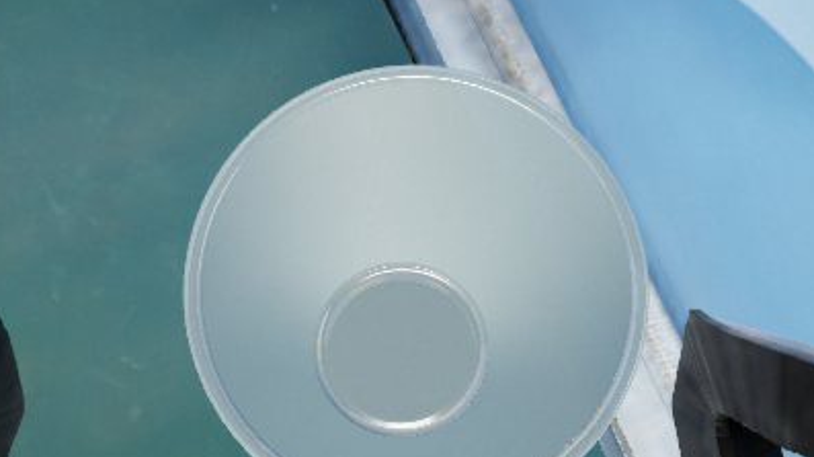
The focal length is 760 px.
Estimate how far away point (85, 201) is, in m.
0.279
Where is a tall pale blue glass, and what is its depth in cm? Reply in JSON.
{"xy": [331, 269], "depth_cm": 24.2}
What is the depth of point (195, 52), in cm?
28.9
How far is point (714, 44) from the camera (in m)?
0.233
